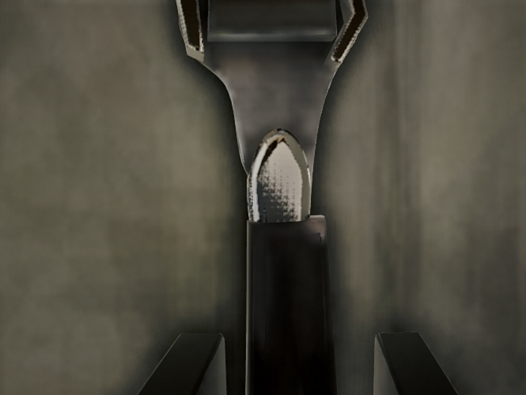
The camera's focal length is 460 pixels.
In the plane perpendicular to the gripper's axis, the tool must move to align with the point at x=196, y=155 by 1.8 cm left and 3.9 cm up.
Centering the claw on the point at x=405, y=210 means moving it 1.9 cm right and 2.9 cm up.
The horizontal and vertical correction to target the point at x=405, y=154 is 1.9 cm right and 3.9 cm up.
